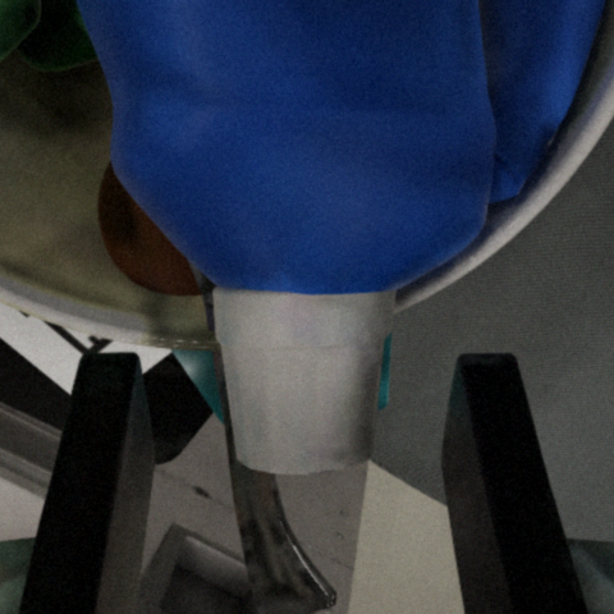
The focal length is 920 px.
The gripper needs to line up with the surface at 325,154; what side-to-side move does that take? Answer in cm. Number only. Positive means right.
+0.3
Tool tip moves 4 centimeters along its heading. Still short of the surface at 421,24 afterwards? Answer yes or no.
No
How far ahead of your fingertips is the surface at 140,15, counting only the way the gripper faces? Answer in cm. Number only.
1.4
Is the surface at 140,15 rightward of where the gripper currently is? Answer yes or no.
No
